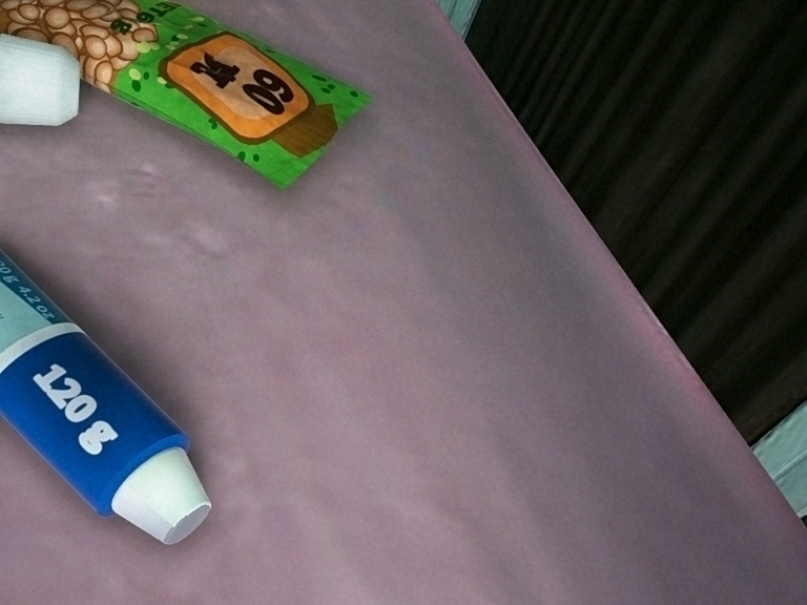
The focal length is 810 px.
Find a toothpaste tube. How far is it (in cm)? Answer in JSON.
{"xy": [58, 364], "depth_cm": 27.1}
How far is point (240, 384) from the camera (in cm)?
32.3
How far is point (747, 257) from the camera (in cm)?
60.1
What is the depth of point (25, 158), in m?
0.368
